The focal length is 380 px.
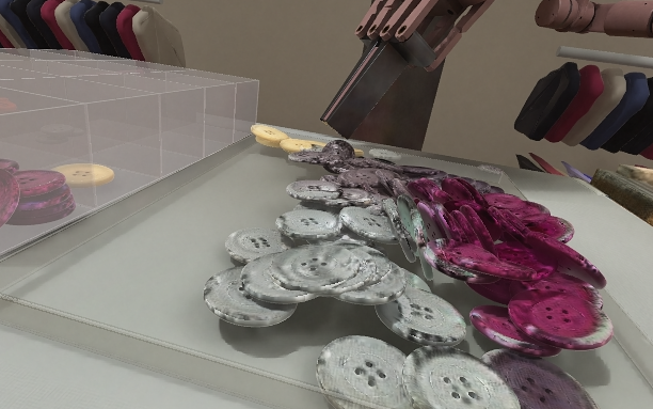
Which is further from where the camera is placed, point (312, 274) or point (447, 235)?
point (447, 235)

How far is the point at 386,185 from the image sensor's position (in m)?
0.188

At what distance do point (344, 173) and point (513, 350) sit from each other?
128 millimetres

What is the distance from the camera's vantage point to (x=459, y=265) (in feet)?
0.409

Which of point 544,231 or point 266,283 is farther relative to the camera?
point 544,231

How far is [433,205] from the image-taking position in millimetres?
150

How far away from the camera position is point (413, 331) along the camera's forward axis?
10.4cm

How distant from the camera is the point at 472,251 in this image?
13.8 cm

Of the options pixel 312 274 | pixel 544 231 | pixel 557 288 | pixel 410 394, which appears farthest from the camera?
pixel 544 231

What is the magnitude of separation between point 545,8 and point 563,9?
40mm

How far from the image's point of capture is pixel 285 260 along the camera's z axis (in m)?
0.117

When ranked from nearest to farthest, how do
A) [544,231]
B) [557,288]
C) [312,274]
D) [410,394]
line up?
[410,394] → [312,274] → [557,288] → [544,231]

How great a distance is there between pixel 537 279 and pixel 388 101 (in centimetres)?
64.8

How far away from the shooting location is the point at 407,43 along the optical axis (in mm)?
227

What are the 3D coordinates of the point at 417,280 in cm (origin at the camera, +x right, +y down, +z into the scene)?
(3.3, 2.7, 14.0)

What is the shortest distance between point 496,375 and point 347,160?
166 mm

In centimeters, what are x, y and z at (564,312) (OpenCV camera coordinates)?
(7.1, 3.2, 11.8)

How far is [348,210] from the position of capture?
0.157 metres

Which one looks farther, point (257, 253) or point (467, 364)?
point (257, 253)

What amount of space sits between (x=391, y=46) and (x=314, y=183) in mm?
111

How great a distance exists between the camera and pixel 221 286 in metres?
0.107

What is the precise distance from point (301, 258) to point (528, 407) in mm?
69

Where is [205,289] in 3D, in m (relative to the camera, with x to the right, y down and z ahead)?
(-0.034, 0.024, 0.103)
